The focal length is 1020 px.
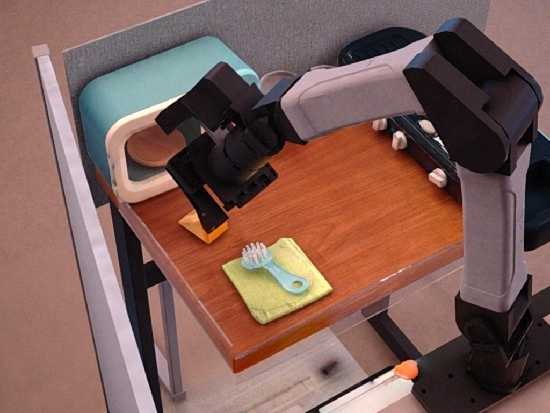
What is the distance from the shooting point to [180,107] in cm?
120.7

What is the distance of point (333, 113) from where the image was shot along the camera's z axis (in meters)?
1.04

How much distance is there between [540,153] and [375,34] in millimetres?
340

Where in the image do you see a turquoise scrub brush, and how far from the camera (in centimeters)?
[265, 260], 130.2 centimeters

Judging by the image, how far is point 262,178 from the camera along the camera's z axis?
49.88 inches

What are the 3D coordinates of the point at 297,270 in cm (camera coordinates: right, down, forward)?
(2.9, 8.3, 131.5)

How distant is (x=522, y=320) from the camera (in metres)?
1.17

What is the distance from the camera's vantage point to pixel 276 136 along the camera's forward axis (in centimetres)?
109.0

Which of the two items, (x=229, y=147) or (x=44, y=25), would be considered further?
(x=44, y=25)

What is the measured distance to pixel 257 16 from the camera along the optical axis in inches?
57.50

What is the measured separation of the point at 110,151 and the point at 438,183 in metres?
0.45

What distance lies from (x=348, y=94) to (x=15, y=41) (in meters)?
1.98

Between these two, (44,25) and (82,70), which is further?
(44,25)

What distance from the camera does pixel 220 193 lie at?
122.9cm

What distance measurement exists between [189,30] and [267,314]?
41.7 centimetres

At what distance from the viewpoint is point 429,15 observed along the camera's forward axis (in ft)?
5.49

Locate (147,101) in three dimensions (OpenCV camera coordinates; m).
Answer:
(-0.165, -0.135, 1.320)

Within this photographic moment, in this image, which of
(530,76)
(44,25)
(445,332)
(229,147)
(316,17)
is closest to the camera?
(530,76)
